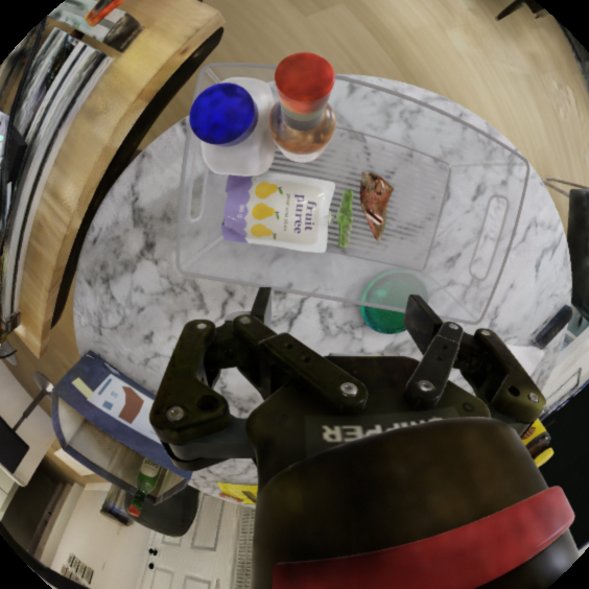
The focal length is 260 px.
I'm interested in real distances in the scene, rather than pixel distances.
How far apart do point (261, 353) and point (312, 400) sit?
2.8cm

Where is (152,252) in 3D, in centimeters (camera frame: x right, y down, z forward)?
(-18.0, -5.4, 29.9)

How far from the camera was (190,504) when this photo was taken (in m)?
1.08

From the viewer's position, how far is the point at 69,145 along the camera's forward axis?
0.19 m

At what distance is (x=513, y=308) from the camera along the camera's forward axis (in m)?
0.32

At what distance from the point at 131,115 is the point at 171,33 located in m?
0.10

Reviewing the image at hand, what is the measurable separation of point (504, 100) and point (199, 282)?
147.0 centimetres

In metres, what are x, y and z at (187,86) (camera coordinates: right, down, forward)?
(-0.437, -0.845, 0.766)

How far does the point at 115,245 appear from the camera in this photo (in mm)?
295

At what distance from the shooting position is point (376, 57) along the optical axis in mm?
704

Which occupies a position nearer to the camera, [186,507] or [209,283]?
[209,283]

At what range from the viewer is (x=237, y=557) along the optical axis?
894 millimetres

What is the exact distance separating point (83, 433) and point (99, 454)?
68 millimetres

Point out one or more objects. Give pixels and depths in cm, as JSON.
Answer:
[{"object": "sauce bottle", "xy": [320, 130], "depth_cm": 14.3}, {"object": "green bottle", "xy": [150, 469], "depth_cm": 43.9}, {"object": "fruit puree packet", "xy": [267, 211], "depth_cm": 24.4}, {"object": "wrapped sweet", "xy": [372, 183], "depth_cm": 25.2}, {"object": "white bottle", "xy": [242, 125], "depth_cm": 12.3}]

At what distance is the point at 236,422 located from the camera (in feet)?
0.24

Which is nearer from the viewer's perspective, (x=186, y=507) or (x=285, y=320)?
(x=285, y=320)

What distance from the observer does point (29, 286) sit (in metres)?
0.26

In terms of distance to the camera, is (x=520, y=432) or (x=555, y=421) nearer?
(x=520, y=432)
